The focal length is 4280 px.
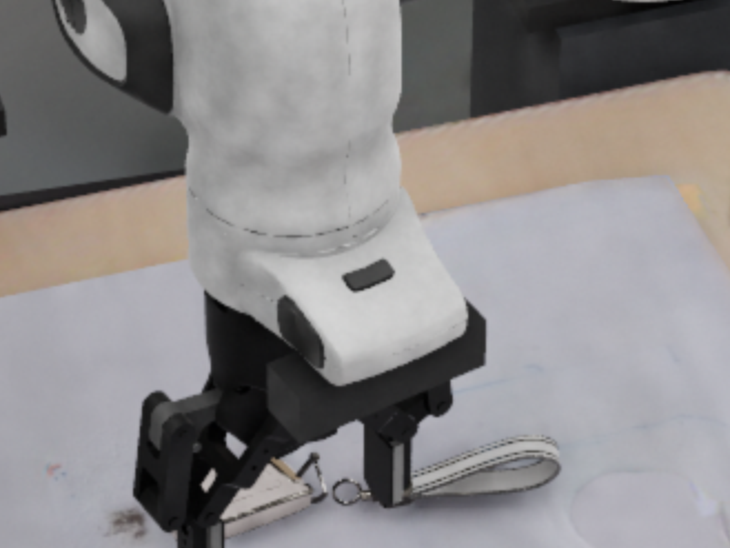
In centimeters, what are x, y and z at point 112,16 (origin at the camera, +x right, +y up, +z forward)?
(-10.2, 10.3, 171.8)

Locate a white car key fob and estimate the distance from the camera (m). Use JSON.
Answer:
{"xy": [471, 478], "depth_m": 2.028}

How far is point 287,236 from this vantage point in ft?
5.641

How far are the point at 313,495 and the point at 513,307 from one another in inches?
6.63

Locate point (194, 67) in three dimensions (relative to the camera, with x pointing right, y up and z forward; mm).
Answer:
(-68, 82, 1692)

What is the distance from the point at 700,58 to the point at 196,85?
70.1 centimetres

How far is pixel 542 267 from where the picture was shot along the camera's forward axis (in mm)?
2162

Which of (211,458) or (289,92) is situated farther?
(211,458)

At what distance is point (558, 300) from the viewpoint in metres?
2.143

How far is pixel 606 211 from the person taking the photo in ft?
7.201

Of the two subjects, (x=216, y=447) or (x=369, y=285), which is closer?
(x=369, y=285)

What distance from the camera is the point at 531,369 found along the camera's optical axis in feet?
6.902

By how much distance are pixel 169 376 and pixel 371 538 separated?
150mm

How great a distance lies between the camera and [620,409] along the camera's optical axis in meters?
2.082

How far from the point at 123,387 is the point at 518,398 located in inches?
7.60

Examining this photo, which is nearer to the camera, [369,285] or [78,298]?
[369,285]

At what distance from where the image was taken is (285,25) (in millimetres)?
1654

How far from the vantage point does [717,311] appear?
2.137m
